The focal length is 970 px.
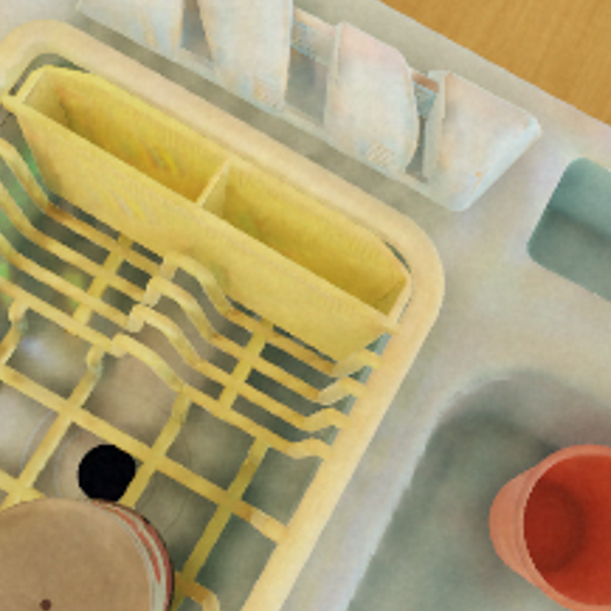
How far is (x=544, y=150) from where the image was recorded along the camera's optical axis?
26.0 cm

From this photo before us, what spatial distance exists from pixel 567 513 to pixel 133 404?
13.6cm

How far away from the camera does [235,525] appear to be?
28.9 centimetres

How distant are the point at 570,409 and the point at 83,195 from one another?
14.7 cm

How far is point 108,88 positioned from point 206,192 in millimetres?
37

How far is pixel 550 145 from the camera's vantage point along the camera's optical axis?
0.855 feet

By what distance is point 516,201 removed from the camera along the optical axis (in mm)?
257

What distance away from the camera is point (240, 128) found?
25.1 centimetres

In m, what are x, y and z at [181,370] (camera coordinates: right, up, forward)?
(-0.037, -0.019, 0.297)

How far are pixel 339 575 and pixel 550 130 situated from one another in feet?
0.42

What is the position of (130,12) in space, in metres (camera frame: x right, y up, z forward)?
(-0.045, 0.076, 0.252)

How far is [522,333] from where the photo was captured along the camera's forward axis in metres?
0.25

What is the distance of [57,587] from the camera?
22.0cm

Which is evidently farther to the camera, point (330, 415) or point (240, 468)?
point (240, 468)

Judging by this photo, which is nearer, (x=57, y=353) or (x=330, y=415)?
(x=330, y=415)

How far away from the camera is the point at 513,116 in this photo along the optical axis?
0.795ft
